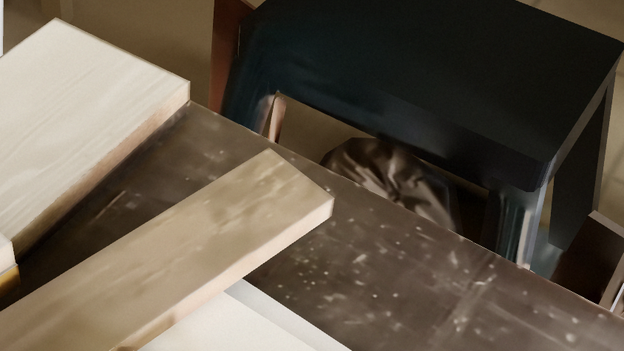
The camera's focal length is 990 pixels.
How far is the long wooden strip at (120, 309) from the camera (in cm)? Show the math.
Real size: about 6.1 cm
Opposite edges: (88, 257), (143, 346)
Apparent size = sqrt((143 - 88)^2 + (346 - 257)^2) = 105 px
Depth = focal length * real size / apparent size = 990 * 6.1 / 105 = 57.5 cm
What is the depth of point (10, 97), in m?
0.69
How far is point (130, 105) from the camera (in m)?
0.69
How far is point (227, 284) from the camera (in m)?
0.58
